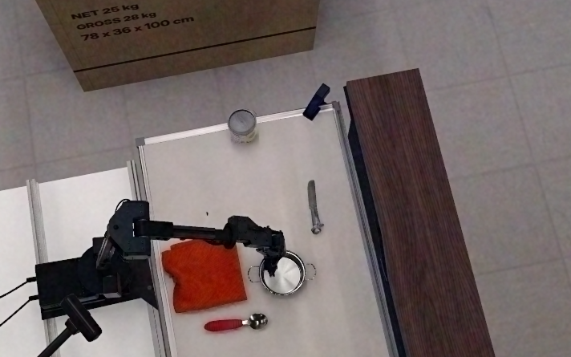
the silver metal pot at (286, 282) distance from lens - 1.9 metres
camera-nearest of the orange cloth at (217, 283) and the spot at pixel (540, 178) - the orange cloth at (217, 283)
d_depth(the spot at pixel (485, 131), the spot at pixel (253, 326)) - 0.9 metres
